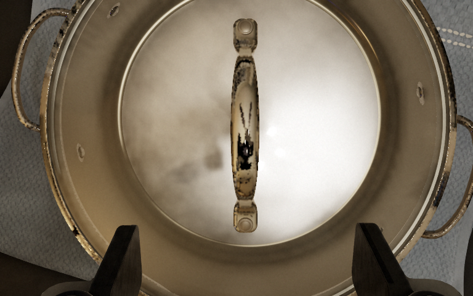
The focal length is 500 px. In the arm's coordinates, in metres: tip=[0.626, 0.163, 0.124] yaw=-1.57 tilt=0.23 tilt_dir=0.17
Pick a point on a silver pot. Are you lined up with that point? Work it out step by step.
Silver pot: at (17, 85)
Spot straight below the gripper: (249, 189)
Offset right in the image ≈ -0.155 m
Offset up in the image ≈ 0.053 m
Image right, in the arm's axes = (cos(yaw), sin(yaw)) = (cos(-1.57), sin(-1.57)) = (0.001, -1.000)
Image up, in the arm's axes = (-sin(yaw), cos(yaw)) = (1.000, 0.001)
Move = offset right × image right + offset up × image up = -0.155 × (0.001, -1.000) + 0.053 × (1.000, 0.001) = (0.053, 0.155) m
New position = tip + move = (0.626, 0.163) + (0.053, 0.155) = (0.679, 0.318) m
Length of the move = √(0.053² + 0.155²) = 0.164 m
Lined up (within 0.02 m)? 0.164 ≥ 0.02, so no
